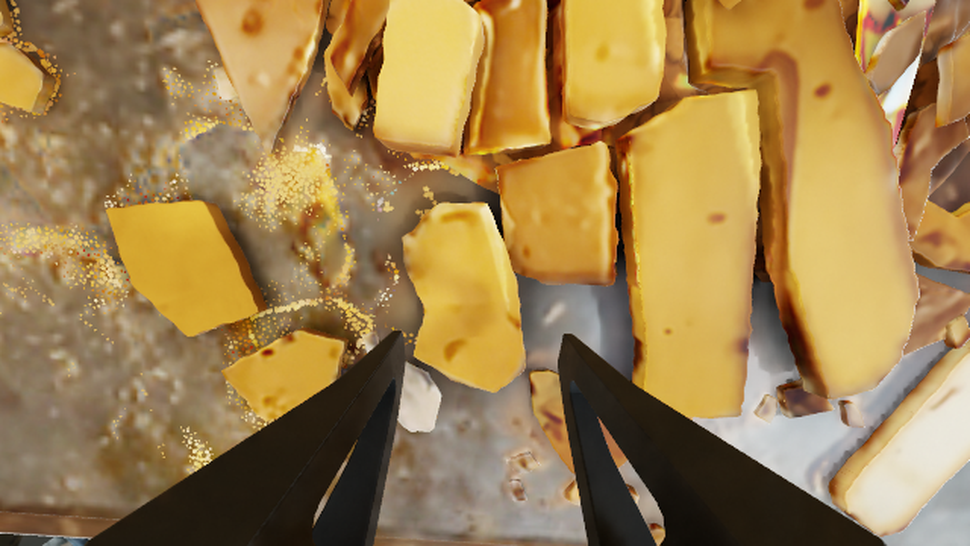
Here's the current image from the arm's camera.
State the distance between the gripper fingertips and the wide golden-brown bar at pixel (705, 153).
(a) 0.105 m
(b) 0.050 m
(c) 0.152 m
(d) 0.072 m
a

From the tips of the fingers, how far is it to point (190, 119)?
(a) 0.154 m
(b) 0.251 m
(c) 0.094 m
a

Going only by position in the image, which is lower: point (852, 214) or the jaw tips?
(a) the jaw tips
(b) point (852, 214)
a

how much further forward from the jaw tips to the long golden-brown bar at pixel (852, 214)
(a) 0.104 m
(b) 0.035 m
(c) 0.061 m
b

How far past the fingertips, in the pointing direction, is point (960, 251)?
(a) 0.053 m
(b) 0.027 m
a

